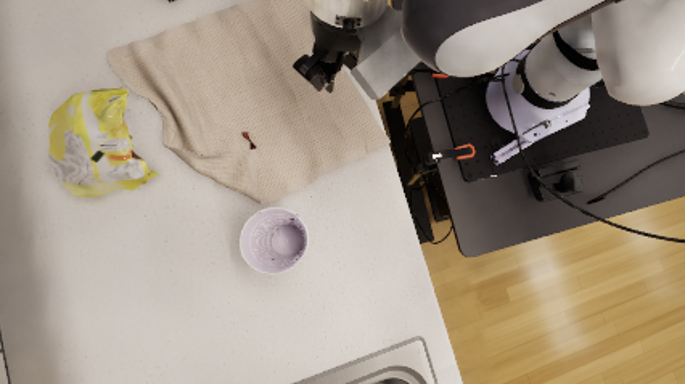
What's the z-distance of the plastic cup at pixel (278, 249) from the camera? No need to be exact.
It's about 66 cm away.
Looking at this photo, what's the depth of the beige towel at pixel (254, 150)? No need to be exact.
I'd estimate 68 cm.
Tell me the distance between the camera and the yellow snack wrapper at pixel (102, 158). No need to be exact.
Roughly 63 cm from the viewpoint.
